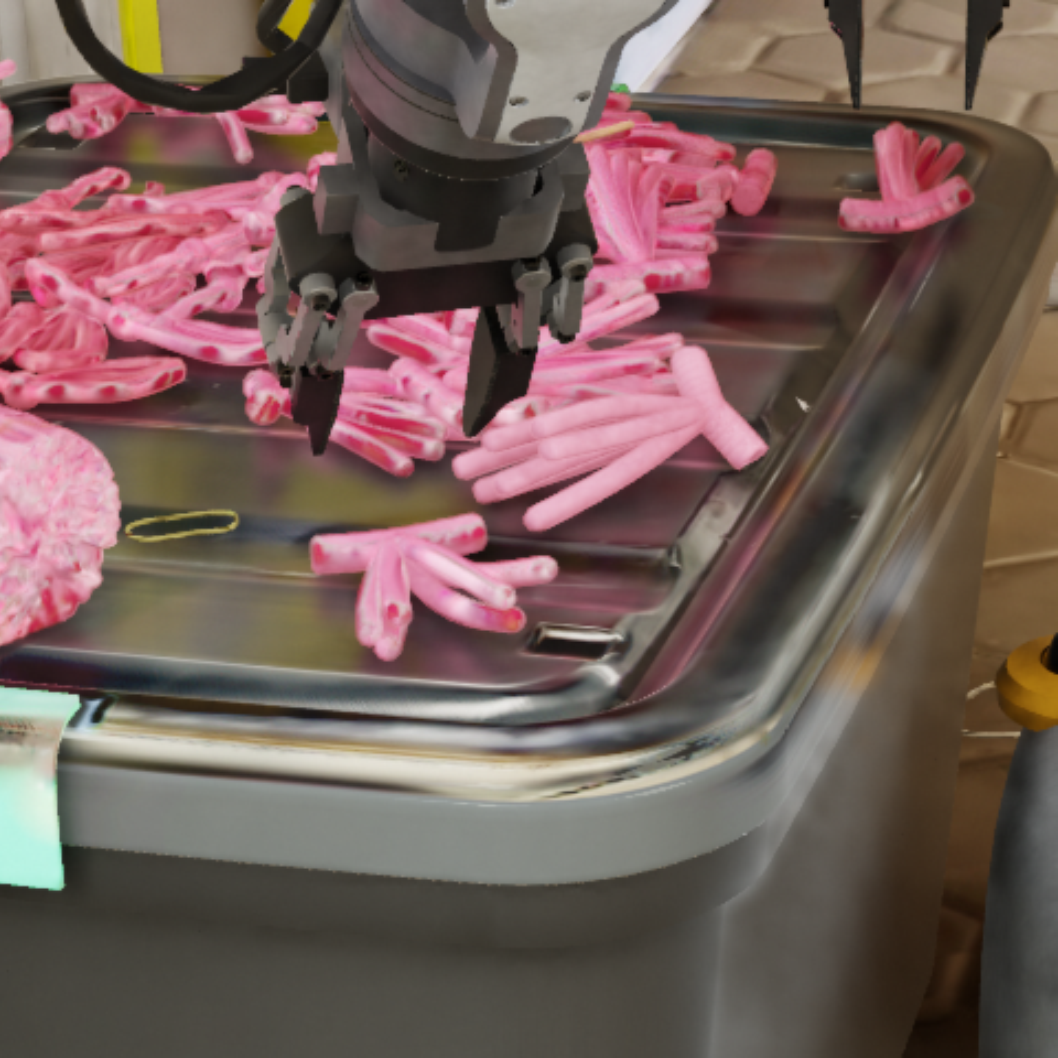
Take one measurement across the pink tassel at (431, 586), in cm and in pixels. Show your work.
Real span ≈ 6.4 cm
Edges: (357, 597), (557, 568)
Span in pixels = √((557 − 357)² + (597 − 568)²) = 202 px
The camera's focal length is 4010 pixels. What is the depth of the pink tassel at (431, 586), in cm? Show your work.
Distance = focal length × real span / span in pixels = 4010 × 6.4 / 202 = 127.0 cm
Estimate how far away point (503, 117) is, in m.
1.03
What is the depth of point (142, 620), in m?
1.26
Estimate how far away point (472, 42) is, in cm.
104.2
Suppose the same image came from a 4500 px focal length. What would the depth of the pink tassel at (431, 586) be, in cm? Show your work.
Distance = focal length × real span / span in pixels = 4500 × 6.4 / 202 = 142.6 cm
